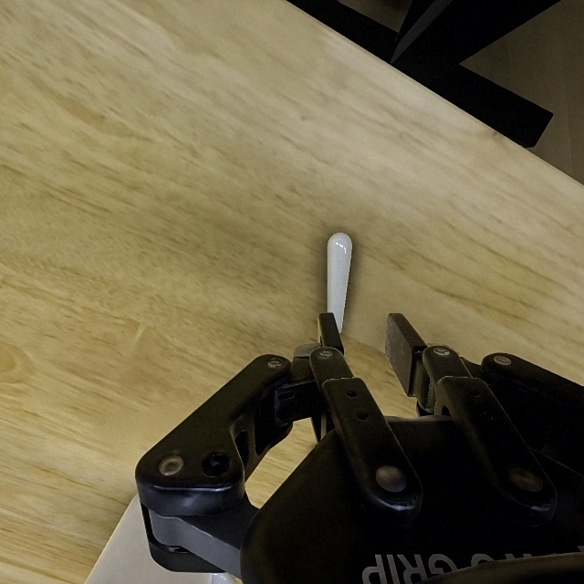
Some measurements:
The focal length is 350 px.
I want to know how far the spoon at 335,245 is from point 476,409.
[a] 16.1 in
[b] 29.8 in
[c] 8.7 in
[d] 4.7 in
d
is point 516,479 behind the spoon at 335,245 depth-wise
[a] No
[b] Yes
a
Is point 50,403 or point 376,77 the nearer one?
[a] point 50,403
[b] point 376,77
b
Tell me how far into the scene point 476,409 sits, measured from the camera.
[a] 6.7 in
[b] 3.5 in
b
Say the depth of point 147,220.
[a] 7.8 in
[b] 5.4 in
a
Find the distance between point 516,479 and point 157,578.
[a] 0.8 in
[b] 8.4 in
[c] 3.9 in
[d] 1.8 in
b
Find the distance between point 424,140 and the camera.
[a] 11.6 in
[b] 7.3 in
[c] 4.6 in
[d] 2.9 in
b
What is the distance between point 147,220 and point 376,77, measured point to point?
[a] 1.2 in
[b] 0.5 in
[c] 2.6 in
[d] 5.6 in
d
